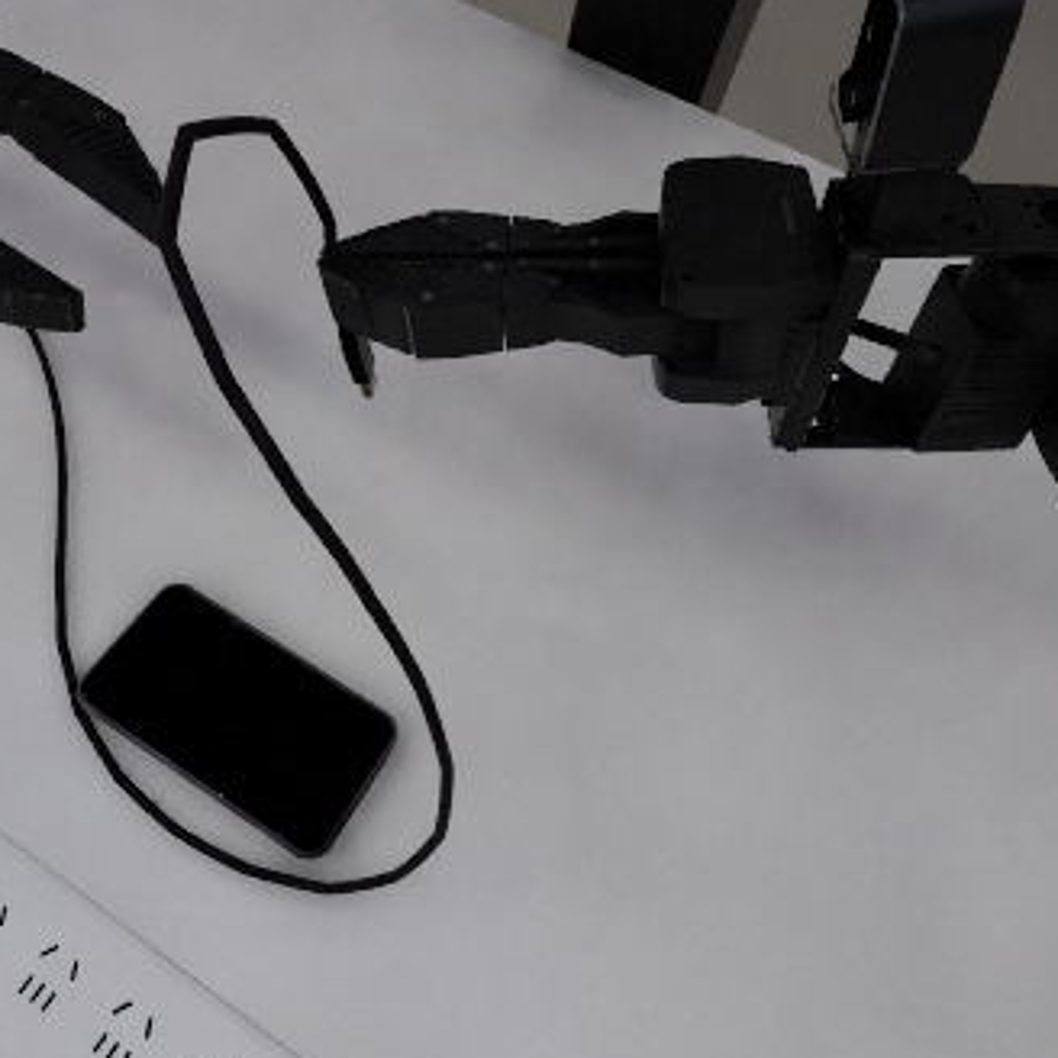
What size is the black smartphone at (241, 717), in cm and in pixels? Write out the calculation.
Real size ≈ 15.3 cm
Edge pixels: (119, 636), (364, 799)
Apparent size = √((364 − 119)² + (799 − 636)²) = 294 px
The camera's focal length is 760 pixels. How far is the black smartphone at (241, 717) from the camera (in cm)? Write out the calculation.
Distance = focal length × real size / apparent size = 760 × 15.3 / 294 = 39.6 cm
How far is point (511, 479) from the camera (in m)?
0.48
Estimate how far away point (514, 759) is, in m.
0.40
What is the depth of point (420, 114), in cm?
64.3
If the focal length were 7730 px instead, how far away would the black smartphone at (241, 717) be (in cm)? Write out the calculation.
Distance = focal length × real size / apparent size = 7730 × 15.3 / 294 = 402.3 cm
